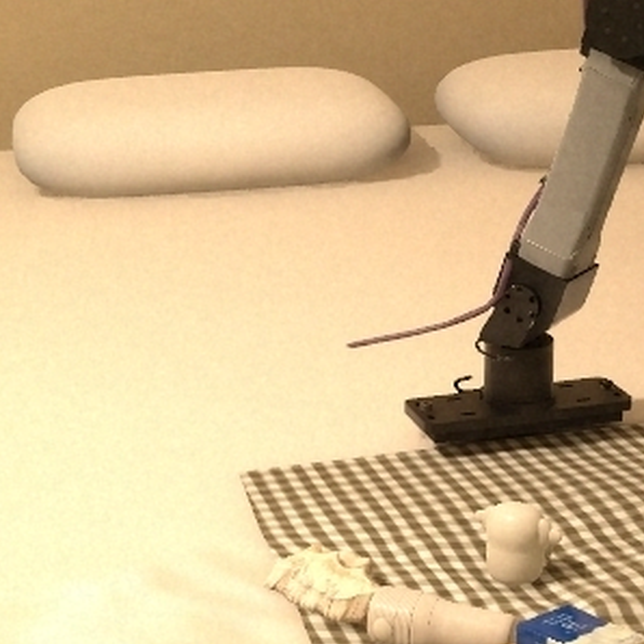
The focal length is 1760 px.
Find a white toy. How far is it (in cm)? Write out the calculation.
Pixel: (517, 539)
Endpoints: (513, 501), (531, 582)
Span in the image = √((531 − 513)² + (582 − 501)²) = 83 px
Actual span ≈ 6.4 cm
Distance = focal length × actual span ÷ span in the image = 1760 × 6.4 ÷ 83 = 135.7 cm
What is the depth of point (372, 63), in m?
2.959
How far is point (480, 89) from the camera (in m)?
2.698
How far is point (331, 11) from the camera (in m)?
2.916
